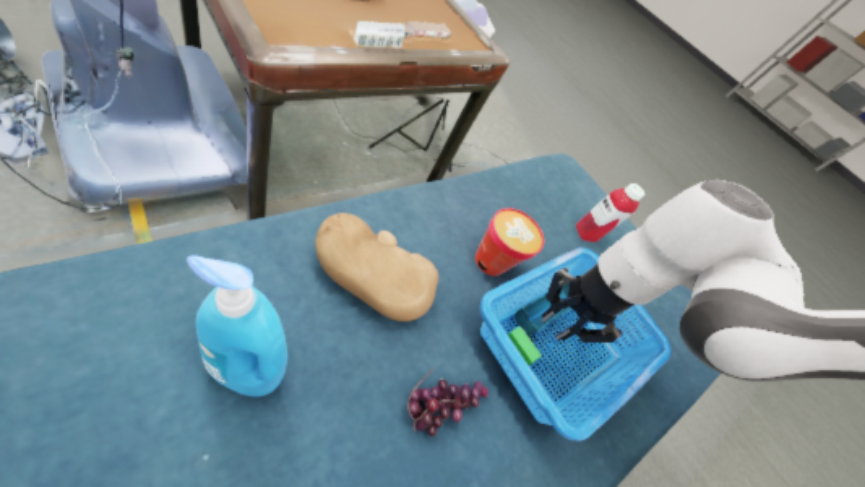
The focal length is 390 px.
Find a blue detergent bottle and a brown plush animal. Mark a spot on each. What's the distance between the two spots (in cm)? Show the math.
Blue detergent bottle: at (252, 357), depth: about 49.5 cm
Brown plush animal: at (388, 276), depth: about 65.9 cm
Offset across the image: about 18.6 cm
Depth offset = 65.9 - 49.5 = 16.4 cm
Straight-line distance = sqrt(offset across the image^2 + depth offset^2) = sqrt(18.6^2 + 16.4^2) = 24.8 cm
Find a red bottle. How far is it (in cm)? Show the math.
Position in the image: (619, 203)
Opposite edges: (581, 238), (629, 196)
Apparent size = sqrt((629 - 581)^2 + (238 - 196)^2) = 64 px
Real size: about 15.8 cm
Distance = focal length * real size / apparent size = 390 * 15.8 / 64 = 96.3 cm
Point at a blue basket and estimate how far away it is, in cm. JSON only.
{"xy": [609, 375], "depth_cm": 75.7}
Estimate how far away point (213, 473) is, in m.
0.51
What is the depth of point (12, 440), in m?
0.46
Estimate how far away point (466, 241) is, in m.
0.89
